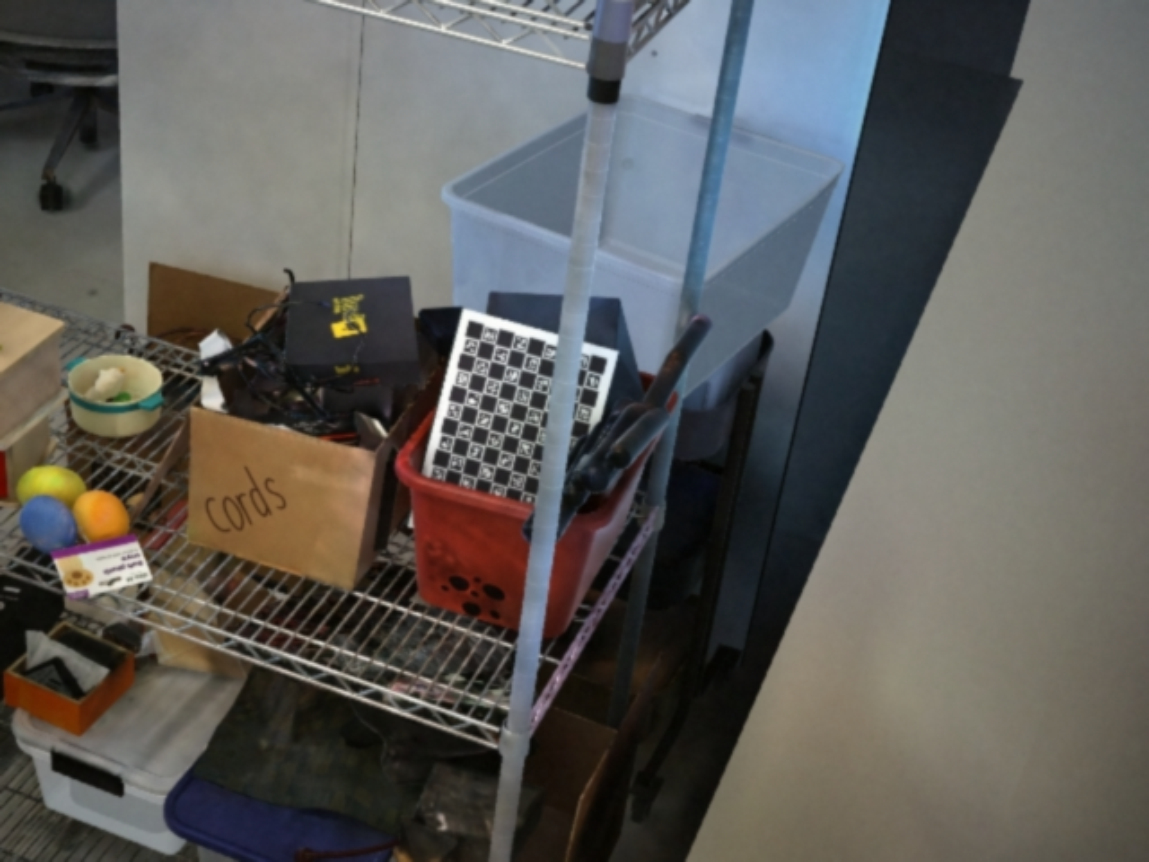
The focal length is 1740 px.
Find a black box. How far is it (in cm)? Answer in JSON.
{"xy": [395, 342], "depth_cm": 212.0}
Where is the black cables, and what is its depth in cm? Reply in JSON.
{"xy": [212, 369], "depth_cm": 210.8}
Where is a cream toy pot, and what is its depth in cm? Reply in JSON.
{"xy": [121, 419], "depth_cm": 233.6}
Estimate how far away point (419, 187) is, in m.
3.032
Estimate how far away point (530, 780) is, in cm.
267.3
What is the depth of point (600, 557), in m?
2.188
